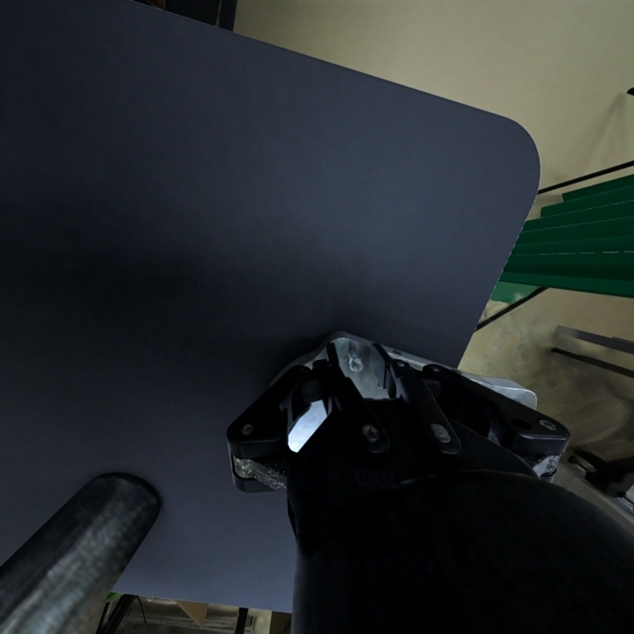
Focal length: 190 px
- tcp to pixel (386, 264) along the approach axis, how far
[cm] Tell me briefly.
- For the fingertips to be even with pixel (386, 264), the arm must advance 2.7 centimetres.
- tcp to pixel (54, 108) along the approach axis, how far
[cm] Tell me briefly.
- For the fingertips to be even with pixel (54, 108), the arm must advance 3.0 centimetres.
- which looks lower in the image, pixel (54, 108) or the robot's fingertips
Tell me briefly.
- The robot's fingertips are lower in the image.
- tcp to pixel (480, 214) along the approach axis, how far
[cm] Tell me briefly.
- For the fingertips to be even with pixel (480, 214), the arm must advance 2.7 centimetres.
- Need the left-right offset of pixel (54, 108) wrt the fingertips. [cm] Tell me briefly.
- The arm's lateral step to align the jaws with pixel (54, 108) is 23.2 centimetres left.
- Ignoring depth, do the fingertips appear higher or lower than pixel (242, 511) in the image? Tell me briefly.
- The fingertips are higher in the image.
